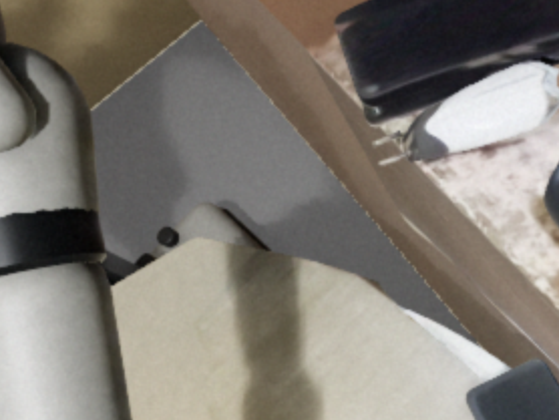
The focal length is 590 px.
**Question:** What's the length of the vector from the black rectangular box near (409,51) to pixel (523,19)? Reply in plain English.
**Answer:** In the real scene, the black rectangular box near (409,51) and pixel (523,19) are separated by 78 mm, point to point.

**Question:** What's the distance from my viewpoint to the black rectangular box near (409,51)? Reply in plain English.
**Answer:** The depth of the black rectangular box near (409,51) is 411 mm.

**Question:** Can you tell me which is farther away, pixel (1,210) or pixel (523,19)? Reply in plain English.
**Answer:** Of pixel (1,210) and pixel (523,19), the one farther from the camera is pixel (523,19).

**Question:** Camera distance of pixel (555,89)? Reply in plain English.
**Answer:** The distance between the camera and pixel (555,89) comes out to 370 mm.

